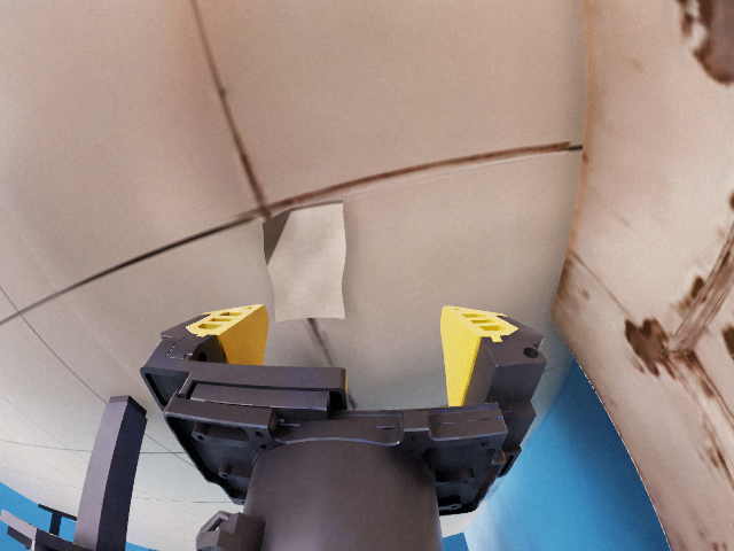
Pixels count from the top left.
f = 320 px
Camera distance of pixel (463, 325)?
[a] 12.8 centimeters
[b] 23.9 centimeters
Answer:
a
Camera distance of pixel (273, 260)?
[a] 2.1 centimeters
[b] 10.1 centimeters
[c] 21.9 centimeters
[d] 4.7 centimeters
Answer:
c
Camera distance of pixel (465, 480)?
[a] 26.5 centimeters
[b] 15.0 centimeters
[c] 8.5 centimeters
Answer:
c
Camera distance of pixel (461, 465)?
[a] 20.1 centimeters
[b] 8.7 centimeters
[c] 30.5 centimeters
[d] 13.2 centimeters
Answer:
b
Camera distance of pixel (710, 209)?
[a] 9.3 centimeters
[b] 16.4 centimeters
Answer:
a
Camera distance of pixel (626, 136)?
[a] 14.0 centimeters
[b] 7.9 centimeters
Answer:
a
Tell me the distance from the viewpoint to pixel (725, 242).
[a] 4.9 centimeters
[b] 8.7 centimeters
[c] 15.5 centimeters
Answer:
b
